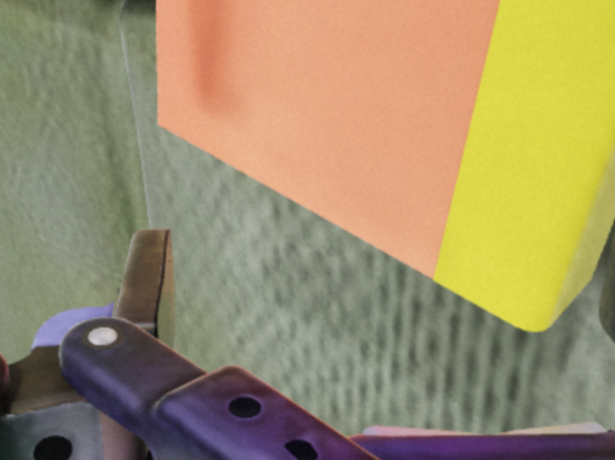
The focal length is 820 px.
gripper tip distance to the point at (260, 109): 4.0 in.
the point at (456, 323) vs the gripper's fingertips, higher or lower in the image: Lower.
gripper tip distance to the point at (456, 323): 7.2 in.
